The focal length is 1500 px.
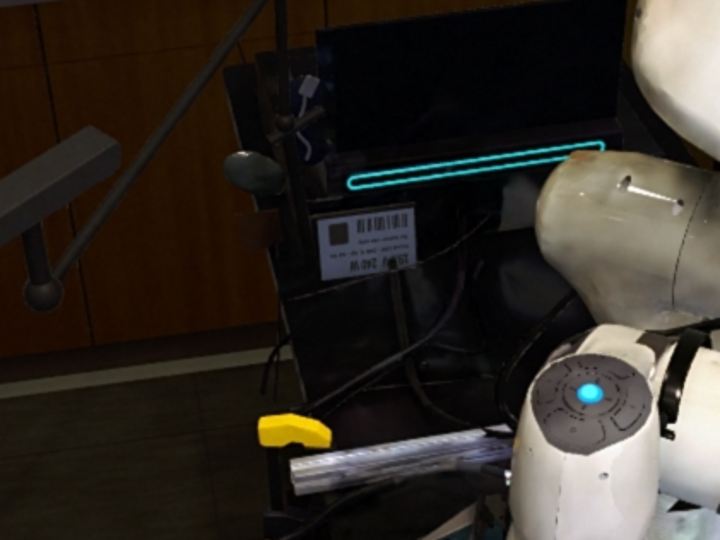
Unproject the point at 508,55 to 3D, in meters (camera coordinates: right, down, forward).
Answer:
(0.165, -0.238, 1.693)

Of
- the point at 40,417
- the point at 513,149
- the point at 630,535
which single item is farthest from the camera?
the point at 40,417

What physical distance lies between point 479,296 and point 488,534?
2.319ft

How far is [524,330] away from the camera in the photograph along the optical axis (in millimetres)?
1644

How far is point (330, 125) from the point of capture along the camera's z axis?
169.2cm

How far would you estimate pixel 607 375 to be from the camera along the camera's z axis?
0.867m

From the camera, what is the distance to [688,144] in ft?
9.448

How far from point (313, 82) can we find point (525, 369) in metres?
0.388

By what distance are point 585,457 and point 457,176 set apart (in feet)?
3.034

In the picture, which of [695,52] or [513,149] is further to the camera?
[513,149]

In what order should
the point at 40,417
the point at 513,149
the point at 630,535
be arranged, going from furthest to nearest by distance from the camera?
the point at 40,417 → the point at 513,149 → the point at 630,535

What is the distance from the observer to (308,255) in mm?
1656

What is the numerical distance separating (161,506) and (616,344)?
5.924 feet

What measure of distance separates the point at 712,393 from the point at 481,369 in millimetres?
692

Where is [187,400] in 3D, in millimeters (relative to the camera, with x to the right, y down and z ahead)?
(-333, 252, 2864)

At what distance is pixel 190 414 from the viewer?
283.0 cm

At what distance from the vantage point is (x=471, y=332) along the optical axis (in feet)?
5.394

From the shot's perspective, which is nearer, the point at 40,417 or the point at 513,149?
the point at 513,149

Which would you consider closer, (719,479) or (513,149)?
(719,479)

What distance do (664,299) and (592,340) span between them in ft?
0.666

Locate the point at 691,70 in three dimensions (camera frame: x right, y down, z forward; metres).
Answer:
(0.191, -0.114, 0.882)

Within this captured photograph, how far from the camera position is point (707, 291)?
1107 millimetres

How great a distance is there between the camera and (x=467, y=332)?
1644 millimetres
